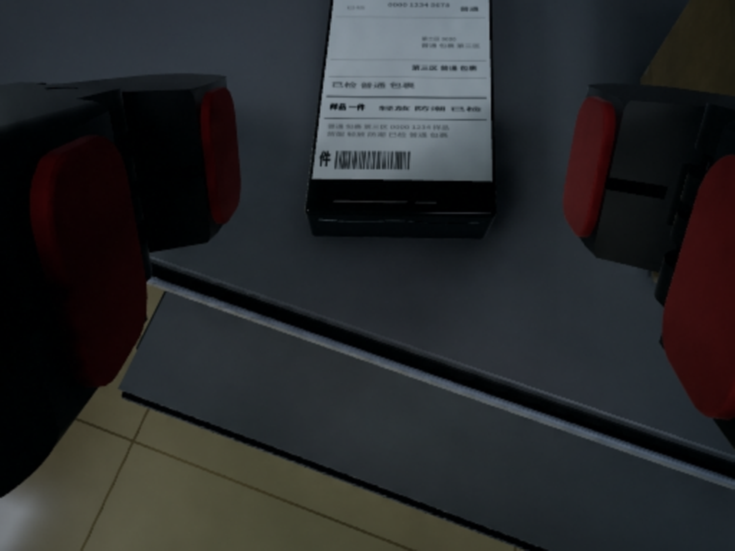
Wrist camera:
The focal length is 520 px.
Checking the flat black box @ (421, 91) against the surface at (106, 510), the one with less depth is the flat black box @ (421, 91).
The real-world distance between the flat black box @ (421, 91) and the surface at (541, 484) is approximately 21.8 in.
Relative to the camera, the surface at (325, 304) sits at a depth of 9.3 in.
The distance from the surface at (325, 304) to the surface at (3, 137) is 7.1 in.
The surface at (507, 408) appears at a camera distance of 8.7 in.
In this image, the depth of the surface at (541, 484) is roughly 25.1 in.
